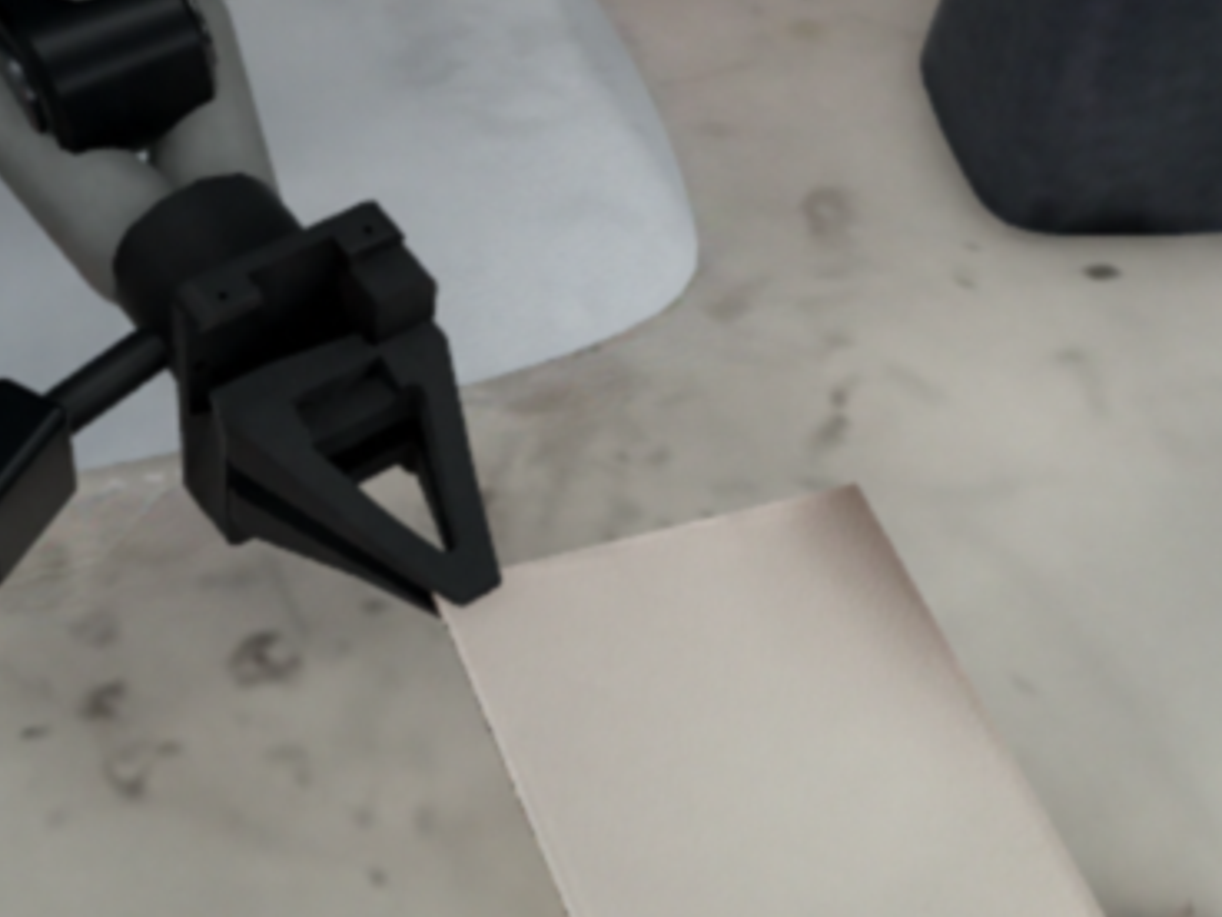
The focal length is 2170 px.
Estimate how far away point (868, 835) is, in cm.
58.8
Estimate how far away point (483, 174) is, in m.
0.820
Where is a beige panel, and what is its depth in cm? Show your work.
Pixel: (755, 822)
Edge pixels: (565, 912), (996, 731)
Apparent span = sqrt((996 - 565)^2 + (912 - 731)^2) = 467 px
Actual span ≈ 13.2 cm
Distance from the camera = focal length * actual span / apparent span = 2170 * 13.2 / 467 = 61.3 cm
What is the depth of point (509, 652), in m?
0.592
